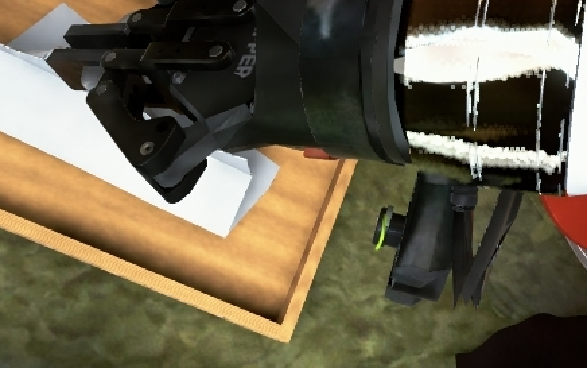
### Need depth of the point at x=62, y=174 from the camera. (Unit: millimeters) Say it as you would aloud.
Three hundred forty-eight millimetres

### Need depth of the point at x=230, y=328 from the camera. (Unit: millimeters) Say it as you would aloud.
Three hundred sixty-one millimetres

### Need depth of the point at x=506, y=50 from the camera. (Unit: millimeters) Say it as you would aloud.
One hundred fifty-three millimetres

### Need depth of the point at x=539, y=318 from the camera. (Unit: millimeters) Say it as you would aloud.
Four hundred nine millimetres

### Need depth of the point at x=575, y=228 from the camera. (Unit: millimeters) Say it as you would aloud.
Three hundred thirty-nine millimetres

### Need depth of the point at x=178, y=100 from the camera. (Unit: millimeters) Say it as you would aloud.
Two hundred forty-two millimetres

### Work out how far the point at x=62, y=174 is from the point at x=178, y=100. (Unit: millimeters) Say it as you would aloud.
One hundred forty-two millimetres

